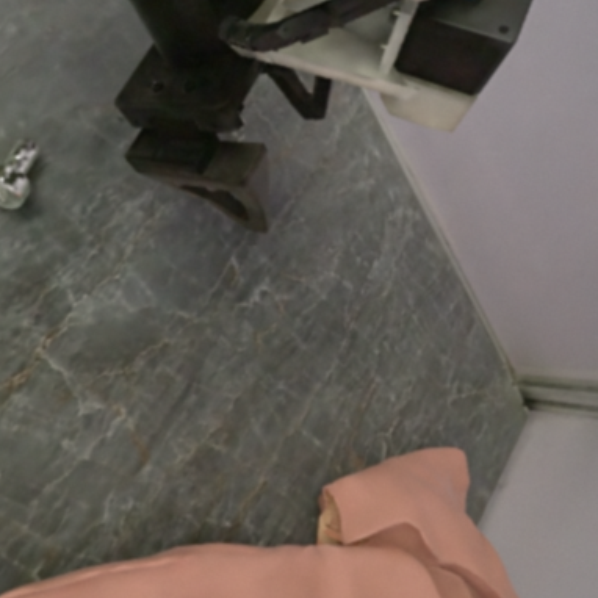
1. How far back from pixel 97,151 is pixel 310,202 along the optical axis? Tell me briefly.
120 millimeters farther.
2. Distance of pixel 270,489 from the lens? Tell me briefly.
Somewhere near 334 millimeters.
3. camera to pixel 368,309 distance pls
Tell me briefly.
That's 416 millimeters.
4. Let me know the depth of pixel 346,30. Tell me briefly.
The camera is 172 millimeters from pixel 346,30.
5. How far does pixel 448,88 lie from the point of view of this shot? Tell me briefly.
It's about 169 millimeters away.
